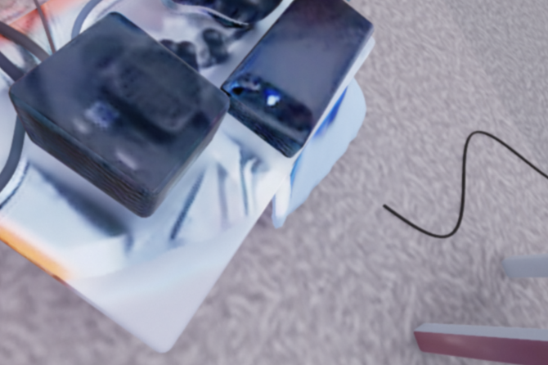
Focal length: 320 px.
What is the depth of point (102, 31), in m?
0.15
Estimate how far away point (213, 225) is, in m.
0.19
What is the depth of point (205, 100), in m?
0.15
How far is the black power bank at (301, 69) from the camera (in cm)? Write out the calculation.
True size ≈ 6.3 cm
Opposite edges: (261, 37), (334, 95)
Apparent size = sqrt((334 - 261)^2 + (95 - 37)^2) = 93 px
Depth = focal length * true size / apparent size = 320 * 6.3 / 93 = 21.7 cm
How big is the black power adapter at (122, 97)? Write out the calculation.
True size ≈ 7.5 cm
Opposite edges: (69, 167), (163, 45)
Apparent size = sqrt((163 - 69)^2 + (167 - 45)^2) = 154 px
